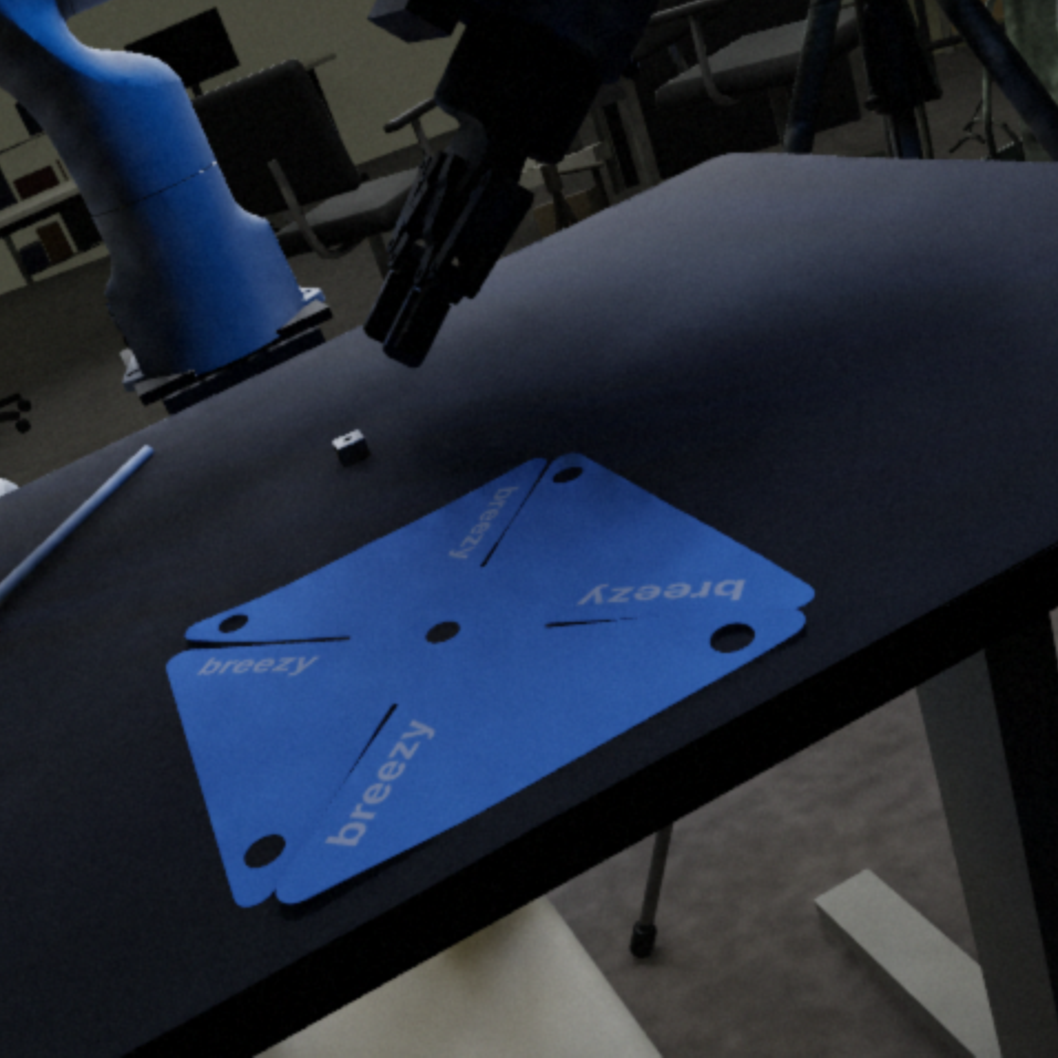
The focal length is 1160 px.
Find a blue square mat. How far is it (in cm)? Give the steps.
Pixel: (640, 552)
Endpoints: (201, 786), (716, 529)
Size in the image = sqrt((716 - 201)^2 + (786 - 529)^2) = 576 px
Actual size: about 21.0 cm
Distance from the camera = focal length * actual size / size in the image = 1160 * 21.0 / 576 = 42.3 cm
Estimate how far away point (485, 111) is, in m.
0.56
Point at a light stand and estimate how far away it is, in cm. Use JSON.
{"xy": [888, 27], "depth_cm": 95.9}
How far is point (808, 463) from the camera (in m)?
0.45
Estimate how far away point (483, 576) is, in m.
0.47
